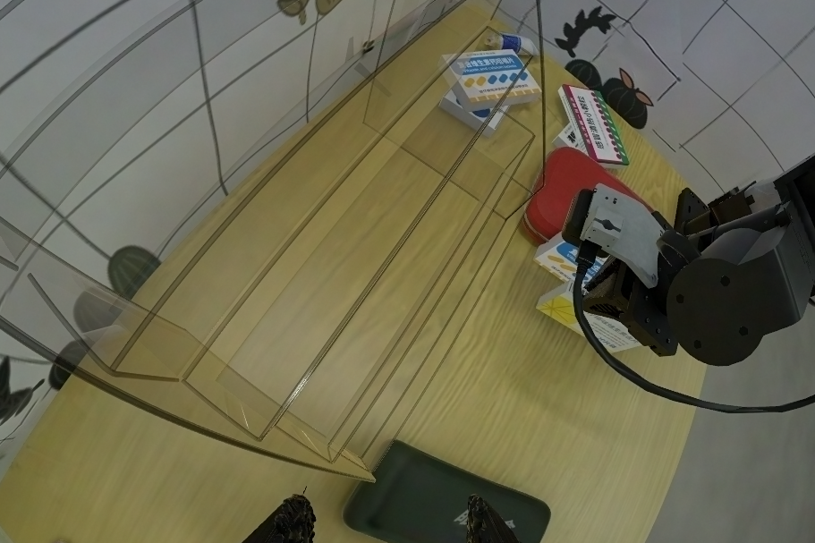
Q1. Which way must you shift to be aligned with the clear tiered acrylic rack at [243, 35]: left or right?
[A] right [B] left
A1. [B]

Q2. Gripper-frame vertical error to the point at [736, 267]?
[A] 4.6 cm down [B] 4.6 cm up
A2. [B]

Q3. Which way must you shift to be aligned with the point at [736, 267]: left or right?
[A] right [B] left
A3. [A]

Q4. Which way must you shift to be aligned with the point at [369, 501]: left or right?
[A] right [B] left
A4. [B]

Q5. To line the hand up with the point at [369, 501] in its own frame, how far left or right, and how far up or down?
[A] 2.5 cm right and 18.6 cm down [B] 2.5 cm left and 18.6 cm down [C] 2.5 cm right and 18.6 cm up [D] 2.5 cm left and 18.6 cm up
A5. [B]

